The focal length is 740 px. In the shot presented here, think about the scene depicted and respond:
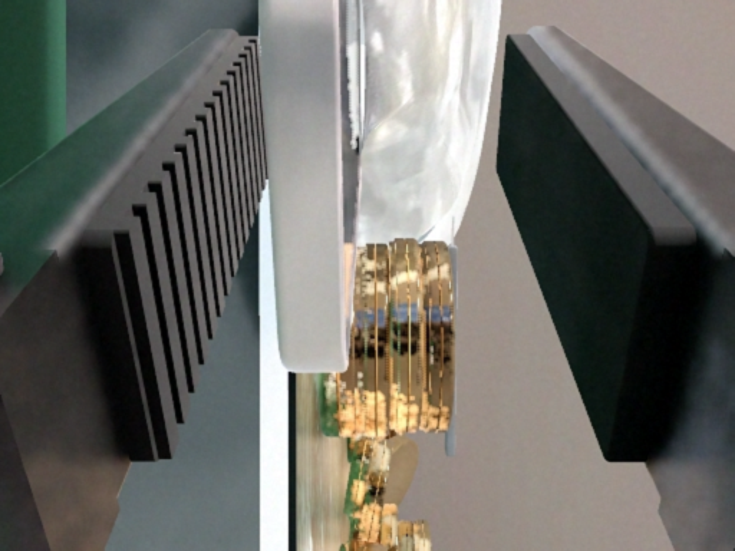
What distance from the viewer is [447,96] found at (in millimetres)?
289

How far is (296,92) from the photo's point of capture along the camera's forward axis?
120 mm

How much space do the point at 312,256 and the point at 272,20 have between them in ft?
0.129

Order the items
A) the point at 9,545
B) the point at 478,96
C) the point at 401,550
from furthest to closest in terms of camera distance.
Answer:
the point at 401,550
the point at 478,96
the point at 9,545

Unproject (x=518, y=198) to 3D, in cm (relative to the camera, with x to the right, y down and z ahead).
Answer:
(1.9, -1.0, 9.3)

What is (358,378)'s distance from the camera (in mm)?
252

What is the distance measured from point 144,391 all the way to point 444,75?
0.240 meters

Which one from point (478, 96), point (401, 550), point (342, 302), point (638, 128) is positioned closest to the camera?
point (638, 128)

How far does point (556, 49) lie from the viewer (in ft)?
0.294

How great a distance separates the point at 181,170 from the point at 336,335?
77 mm

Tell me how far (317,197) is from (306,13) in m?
0.029

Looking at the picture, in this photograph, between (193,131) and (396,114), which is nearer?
(193,131)

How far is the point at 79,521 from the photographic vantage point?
48mm

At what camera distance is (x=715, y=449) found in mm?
45

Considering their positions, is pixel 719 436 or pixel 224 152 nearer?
pixel 719 436

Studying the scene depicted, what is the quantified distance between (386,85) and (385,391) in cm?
10.4

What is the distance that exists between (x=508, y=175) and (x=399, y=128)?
0.191m

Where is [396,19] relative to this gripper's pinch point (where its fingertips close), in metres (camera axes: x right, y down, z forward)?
(0.007, -0.058, 0.133)

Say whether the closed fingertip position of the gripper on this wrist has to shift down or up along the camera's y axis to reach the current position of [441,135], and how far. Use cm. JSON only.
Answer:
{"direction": "up", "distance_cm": 3.2}

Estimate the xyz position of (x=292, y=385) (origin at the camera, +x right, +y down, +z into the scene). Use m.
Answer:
(-0.019, 0.028, 0.190)

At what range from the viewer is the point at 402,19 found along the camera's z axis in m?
0.241

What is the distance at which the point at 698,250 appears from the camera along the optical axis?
48 millimetres

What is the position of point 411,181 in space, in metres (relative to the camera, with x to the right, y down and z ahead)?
(0.018, -0.039, 0.311)

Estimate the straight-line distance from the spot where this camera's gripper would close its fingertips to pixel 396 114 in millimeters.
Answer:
170

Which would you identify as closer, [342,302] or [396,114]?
[342,302]

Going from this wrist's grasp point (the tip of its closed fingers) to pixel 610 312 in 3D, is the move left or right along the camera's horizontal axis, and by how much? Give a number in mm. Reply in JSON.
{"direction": "right", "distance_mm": 16}

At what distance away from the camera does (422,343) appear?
0.249 metres
